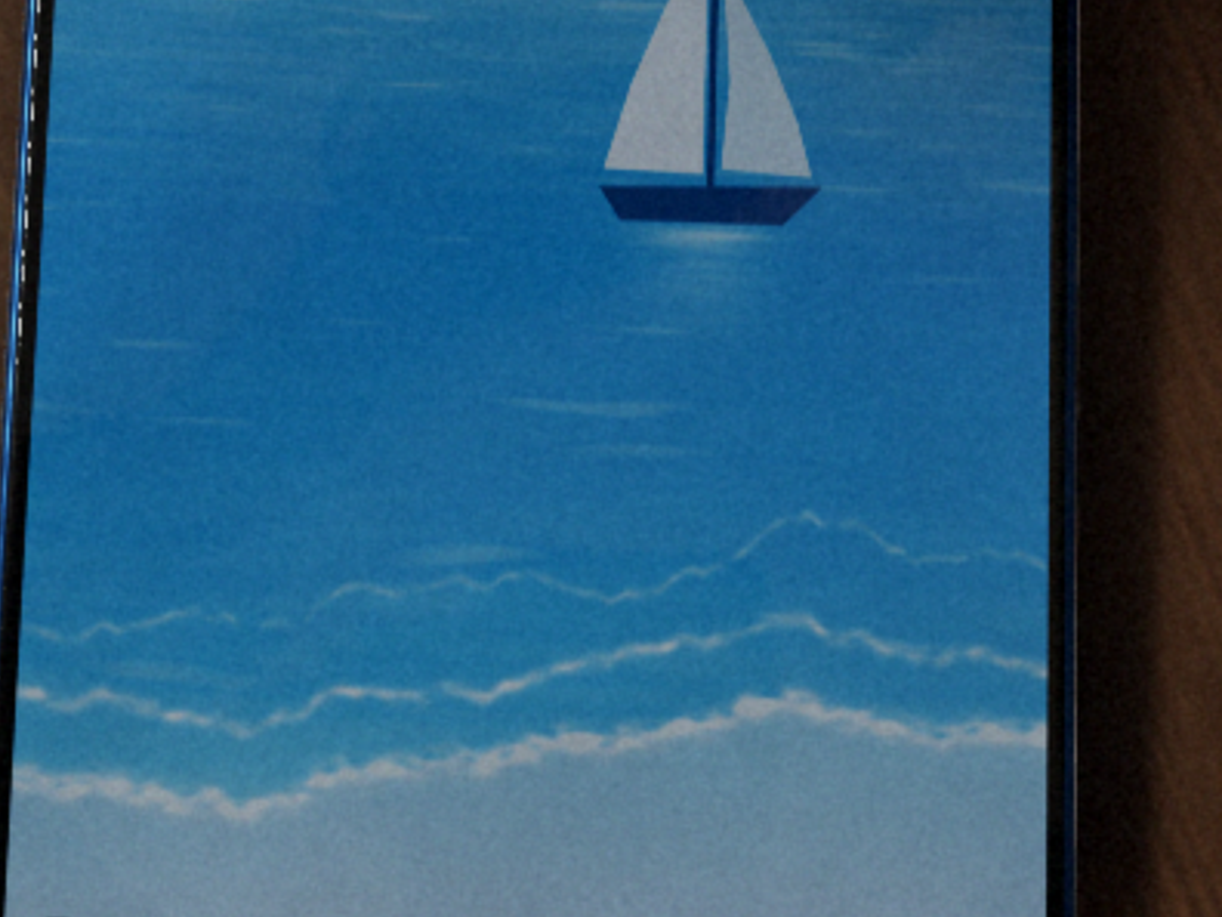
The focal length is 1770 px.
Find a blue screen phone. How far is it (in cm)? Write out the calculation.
Pixel: (720, 736)
Edges: (0, 452), (1076, 457)
Size in the image = √((1076 - 0)² + (457 - 452)²) = 1076 px
True size ≈ 7.7 cm
Depth = focal length × true size / size in the image = 1770 × 7.7 / 1076 = 12.7 cm
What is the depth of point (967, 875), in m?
0.12
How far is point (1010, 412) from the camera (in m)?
0.13
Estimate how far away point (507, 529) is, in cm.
12.6
